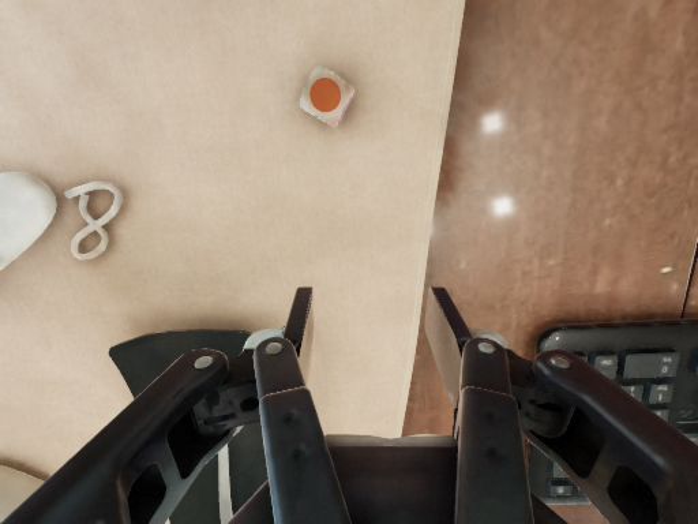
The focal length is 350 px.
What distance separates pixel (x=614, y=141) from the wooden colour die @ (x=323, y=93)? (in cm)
16.5 cm
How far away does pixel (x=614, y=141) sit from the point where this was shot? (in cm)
19.5 cm
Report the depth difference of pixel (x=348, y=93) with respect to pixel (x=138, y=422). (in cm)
8.8 cm
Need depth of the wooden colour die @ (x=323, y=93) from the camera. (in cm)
16.4 cm
